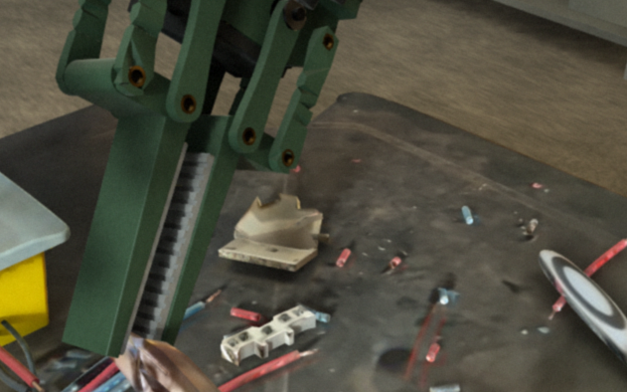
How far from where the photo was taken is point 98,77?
0.238 meters

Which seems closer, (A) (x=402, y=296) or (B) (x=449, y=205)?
(A) (x=402, y=296)

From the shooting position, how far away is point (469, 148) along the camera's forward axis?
1.546 ft

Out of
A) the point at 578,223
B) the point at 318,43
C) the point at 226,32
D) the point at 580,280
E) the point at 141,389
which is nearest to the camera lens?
the point at 141,389

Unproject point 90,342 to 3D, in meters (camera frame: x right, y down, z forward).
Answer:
(-0.066, 0.043, 0.245)

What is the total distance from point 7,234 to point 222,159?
0.098 m

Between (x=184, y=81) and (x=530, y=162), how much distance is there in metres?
0.264

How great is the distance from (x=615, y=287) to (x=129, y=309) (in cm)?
22.3

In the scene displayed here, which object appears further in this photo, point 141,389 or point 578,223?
point 578,223

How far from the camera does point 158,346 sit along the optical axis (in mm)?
239

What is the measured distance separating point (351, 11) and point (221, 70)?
2.03 inches

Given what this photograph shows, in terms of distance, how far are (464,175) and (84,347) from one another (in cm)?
25.5

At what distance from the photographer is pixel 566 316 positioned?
34.4 centimetres

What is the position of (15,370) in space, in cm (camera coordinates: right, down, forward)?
(-10.4, 6.1, 29.1)

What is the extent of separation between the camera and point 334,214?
412 mm

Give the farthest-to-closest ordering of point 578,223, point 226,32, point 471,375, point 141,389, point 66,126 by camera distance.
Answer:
point 66,126, point 578,223, point 471,375, point 226,32, point 141,389

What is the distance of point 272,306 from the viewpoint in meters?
0.351

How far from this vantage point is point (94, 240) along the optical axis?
25.7cm

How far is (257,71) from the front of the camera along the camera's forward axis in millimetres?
273

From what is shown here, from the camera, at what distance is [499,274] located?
1.213ft

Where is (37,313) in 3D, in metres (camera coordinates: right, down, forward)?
(-0.111, 0.047, 0.335)

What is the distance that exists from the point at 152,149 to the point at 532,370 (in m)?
0.171

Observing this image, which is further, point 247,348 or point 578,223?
point 578,223
